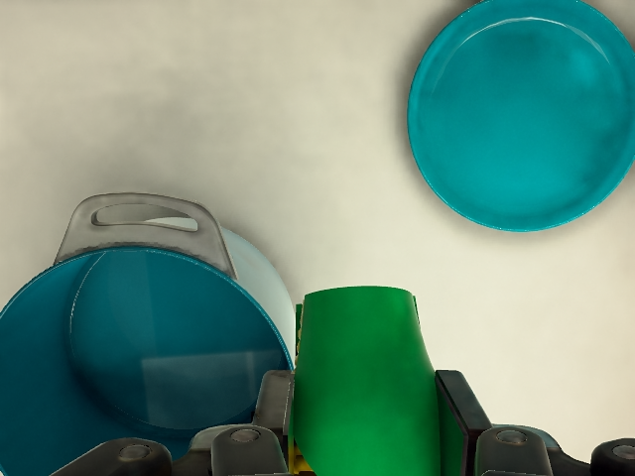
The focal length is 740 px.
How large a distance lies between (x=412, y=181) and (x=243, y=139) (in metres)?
0.076

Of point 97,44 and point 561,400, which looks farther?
point 561,400

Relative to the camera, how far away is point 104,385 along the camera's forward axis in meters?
0.341

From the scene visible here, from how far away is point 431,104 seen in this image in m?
0.313

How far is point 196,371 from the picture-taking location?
1.114 ft

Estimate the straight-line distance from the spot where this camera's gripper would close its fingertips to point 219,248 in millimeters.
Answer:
92

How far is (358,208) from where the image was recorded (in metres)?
0.326

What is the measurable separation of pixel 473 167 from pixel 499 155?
12mm

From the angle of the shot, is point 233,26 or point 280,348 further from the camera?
point 280,348

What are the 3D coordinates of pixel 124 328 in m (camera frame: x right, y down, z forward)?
(-0.088, 0.041, 0.335)

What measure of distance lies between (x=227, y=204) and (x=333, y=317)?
0.546 feet

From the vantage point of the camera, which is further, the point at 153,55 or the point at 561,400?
the point at 561,400

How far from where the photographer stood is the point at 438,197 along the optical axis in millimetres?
325

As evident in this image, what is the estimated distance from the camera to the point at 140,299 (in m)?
0.333

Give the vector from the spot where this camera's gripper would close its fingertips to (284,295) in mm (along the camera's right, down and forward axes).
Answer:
(-25, -16, 135)

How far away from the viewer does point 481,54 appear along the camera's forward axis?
0.310 meters

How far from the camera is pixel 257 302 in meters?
0.250

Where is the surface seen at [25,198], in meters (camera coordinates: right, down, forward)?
(-0.129, -0.017, 0.327)

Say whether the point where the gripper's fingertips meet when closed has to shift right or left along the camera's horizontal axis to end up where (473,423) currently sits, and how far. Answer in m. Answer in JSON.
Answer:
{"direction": "right", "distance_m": 0.019}

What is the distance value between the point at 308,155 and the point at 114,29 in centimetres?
9.7

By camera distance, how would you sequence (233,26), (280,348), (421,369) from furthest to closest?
(280,348)
(233,26)
(421,369)

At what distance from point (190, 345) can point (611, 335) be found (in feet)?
0.632

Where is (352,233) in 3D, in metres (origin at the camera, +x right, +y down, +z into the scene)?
(0.016, -0.002, 0.328)

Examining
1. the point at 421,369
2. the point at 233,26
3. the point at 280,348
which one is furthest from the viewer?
the point at 280,348

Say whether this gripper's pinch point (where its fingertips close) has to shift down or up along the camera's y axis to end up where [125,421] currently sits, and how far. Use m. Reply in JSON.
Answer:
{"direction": "down", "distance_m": 0.045}

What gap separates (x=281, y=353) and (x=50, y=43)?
0.554 ft

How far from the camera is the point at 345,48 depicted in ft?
1.025
